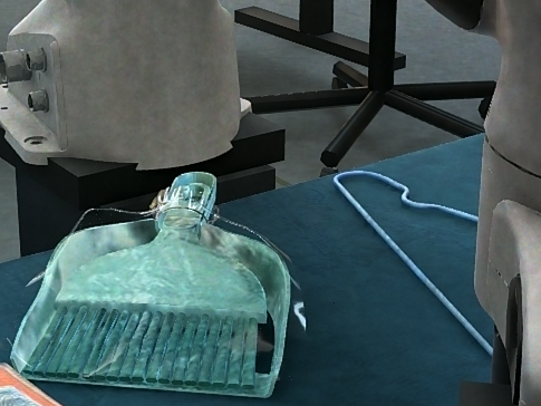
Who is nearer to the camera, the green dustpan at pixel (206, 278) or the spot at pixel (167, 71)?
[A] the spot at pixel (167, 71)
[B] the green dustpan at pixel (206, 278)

[B]

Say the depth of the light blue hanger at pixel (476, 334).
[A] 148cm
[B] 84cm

[B]

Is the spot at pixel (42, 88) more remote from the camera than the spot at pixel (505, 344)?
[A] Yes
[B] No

[A]

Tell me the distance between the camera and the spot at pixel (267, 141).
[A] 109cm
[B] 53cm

[A]

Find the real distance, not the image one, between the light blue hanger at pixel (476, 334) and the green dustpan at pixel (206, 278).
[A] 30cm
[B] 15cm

[B]

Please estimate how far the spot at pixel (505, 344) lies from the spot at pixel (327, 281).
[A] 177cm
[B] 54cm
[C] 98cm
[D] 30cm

[B]

